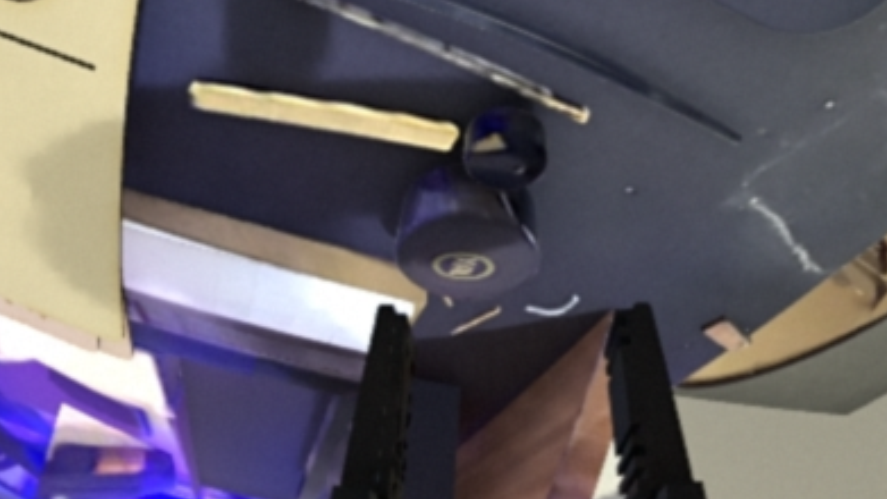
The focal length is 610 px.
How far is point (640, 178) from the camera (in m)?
0.226
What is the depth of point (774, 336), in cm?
119.1
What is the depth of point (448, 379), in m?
0.365
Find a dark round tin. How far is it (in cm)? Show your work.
Location: (500, 246)
Endpoints: (396, 231), (537, 231)
Size in the image = 537 − 396 = 141 px
Actual size ≈ 4.9 cm
Depth = focal length × actual size ÷ size in the image = 610 × 4.9 ÷ 141 = 21.2 cm
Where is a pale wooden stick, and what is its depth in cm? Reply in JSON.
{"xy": [398, 123], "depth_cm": 19.9}
